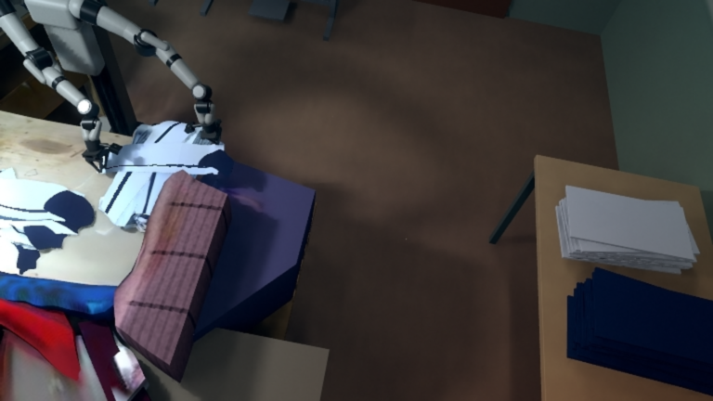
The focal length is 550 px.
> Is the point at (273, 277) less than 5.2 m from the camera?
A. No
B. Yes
B. Yes
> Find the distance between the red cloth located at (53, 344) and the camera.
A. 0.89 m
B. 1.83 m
B. 1.83 m
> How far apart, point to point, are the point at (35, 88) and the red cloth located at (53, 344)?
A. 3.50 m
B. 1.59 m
B. 1.59 m
